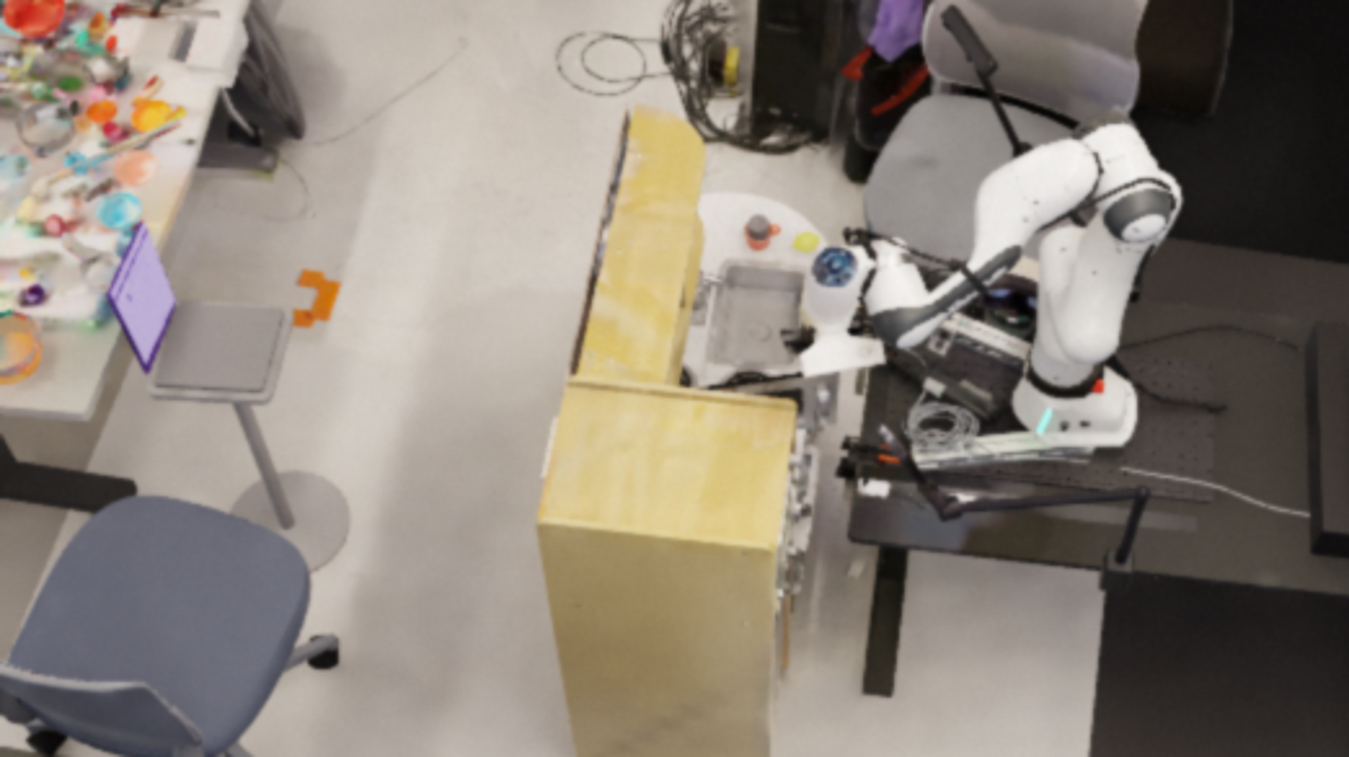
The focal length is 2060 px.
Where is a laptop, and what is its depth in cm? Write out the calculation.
Location: (133, 295)
Edges: (111, 279), (265, 377)
Apparent size = √((265 − 111)² + (377 − 279)²) = 183 px
True size ≈ 32.0 cm
Distance from the camera = focal length × true size / apparent size = 2060 × 32.0 / 183 = 360.2 cm
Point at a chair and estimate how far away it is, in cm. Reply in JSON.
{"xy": [153, 587], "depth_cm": 378.4}
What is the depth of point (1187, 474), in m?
3.69
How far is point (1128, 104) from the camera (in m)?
4.34
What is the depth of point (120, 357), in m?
4.59
